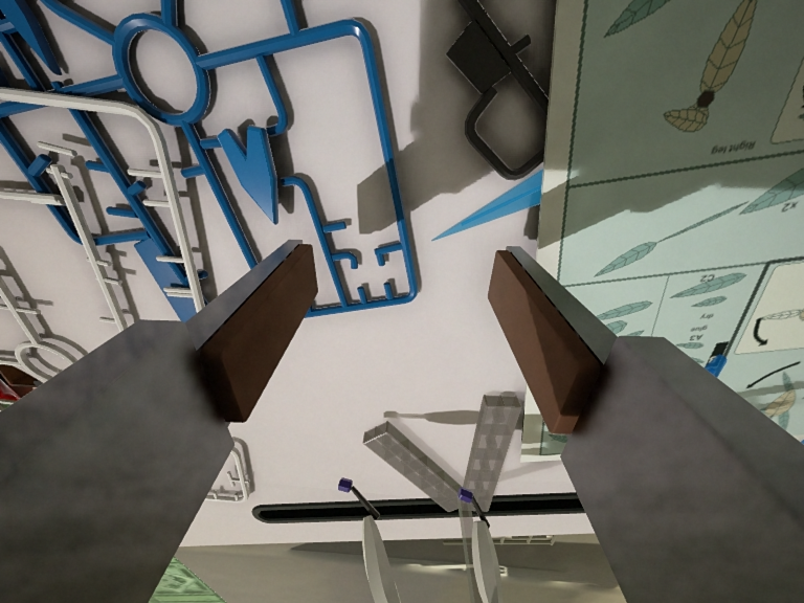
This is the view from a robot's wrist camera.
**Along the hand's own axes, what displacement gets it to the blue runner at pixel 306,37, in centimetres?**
2.6 centimetres left, 5.6 centimetres up, 2.3 centimetres forward

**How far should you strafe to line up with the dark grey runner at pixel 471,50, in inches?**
0.7 inches right

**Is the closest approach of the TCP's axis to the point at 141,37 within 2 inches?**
nope

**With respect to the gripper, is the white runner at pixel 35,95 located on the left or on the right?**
left

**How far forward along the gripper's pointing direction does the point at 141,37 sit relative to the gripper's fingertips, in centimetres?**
2.7 centimetres

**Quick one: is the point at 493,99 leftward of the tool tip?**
nope

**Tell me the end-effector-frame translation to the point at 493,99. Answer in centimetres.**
2.5 centimetres right, 4.2 centimetres up, 2.6 centimetres forward

